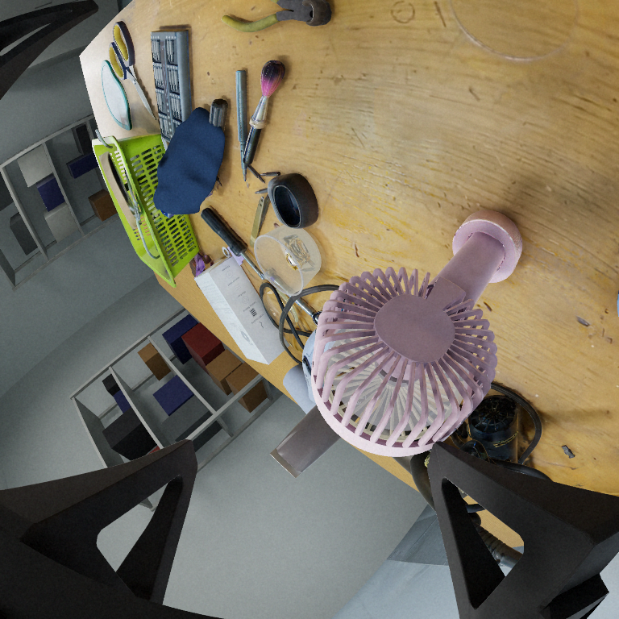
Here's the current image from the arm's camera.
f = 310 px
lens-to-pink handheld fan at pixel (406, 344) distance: 9.8 centimeters
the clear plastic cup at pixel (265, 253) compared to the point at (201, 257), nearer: the clear plastic cup at pixel (265, 253)
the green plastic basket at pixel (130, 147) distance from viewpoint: 33.6 centimeters
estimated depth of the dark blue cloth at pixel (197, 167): 29.9 centimeters
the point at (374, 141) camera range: 18.9 centimeters
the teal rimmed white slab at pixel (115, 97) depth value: 40.2 centimeters
